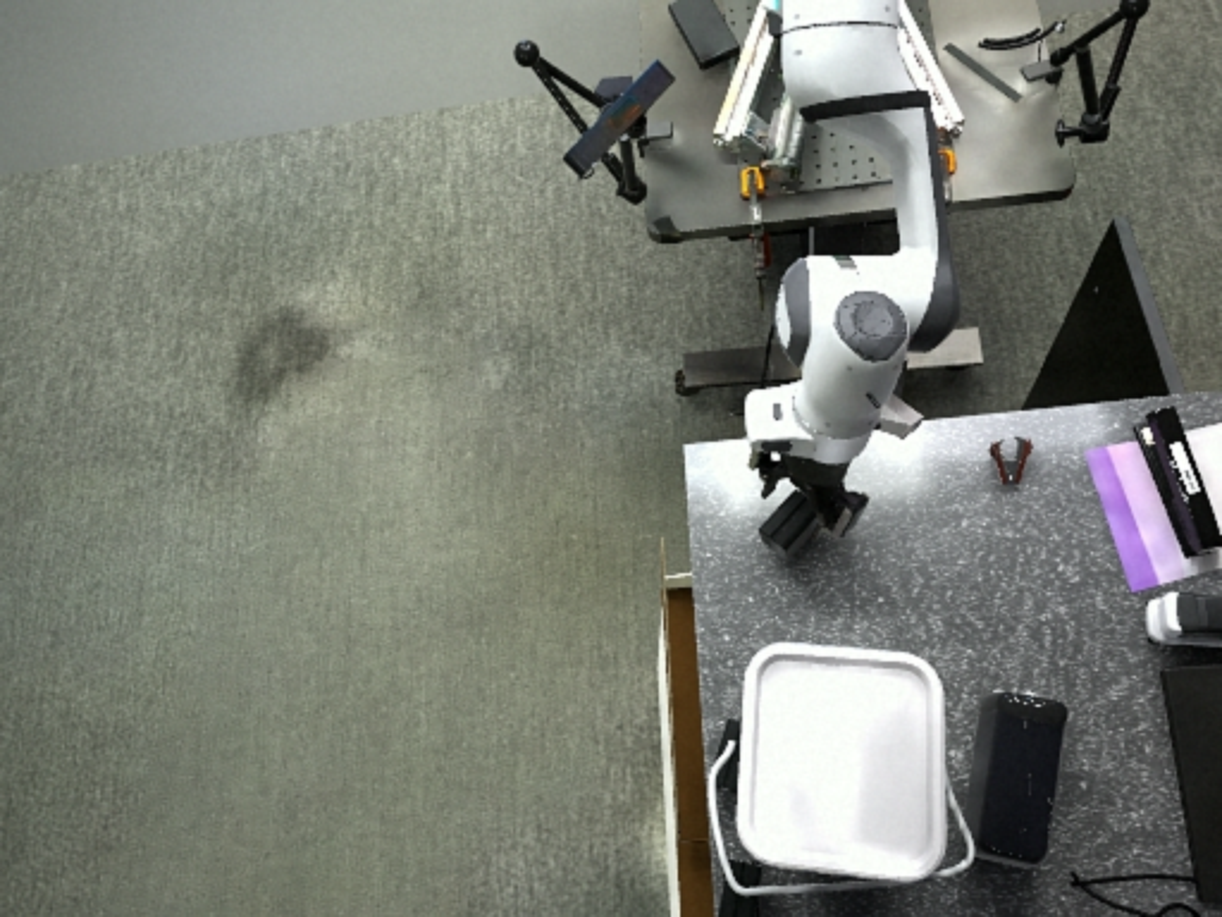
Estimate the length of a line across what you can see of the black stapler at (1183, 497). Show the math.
Actual size ≈ 16.9 cm
Edges: (1151, 410), (1204, 554)
Size in pixels = sqrt((1204 - 1151)^2 + (554 - 410)^2) = 153 px
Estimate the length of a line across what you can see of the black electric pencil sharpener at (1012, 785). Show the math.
Actual size ≈ 16.9 cm
Edges: (1002, 861), (1026, 692)
Size in pixels = sqrt((1026 - 1002)^2 + (861 - 692)^2) = 171 px
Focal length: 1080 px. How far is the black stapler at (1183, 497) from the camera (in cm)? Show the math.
Depth = focal length * actual size / size in pixels = 1080 * 16.9 / 153 = 119.3 cm
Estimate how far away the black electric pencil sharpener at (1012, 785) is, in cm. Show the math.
Depth = focal length * actual size / size in pixels = 1080 * 16.9 / 171 = 106.7 cm
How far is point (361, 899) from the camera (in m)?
2.09
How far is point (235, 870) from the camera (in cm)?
215.6
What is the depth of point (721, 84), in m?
1.65
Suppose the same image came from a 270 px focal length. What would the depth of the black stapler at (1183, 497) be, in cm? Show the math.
Depth = focal length * actual size / size in pixels = 270 * 16.9 / 153 = 29.8 cm
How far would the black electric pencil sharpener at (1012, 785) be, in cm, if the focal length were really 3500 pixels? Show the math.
Depth = focal length * actual size / size in pixels = 3500 * 16.9 / 171 = 345.9 cm
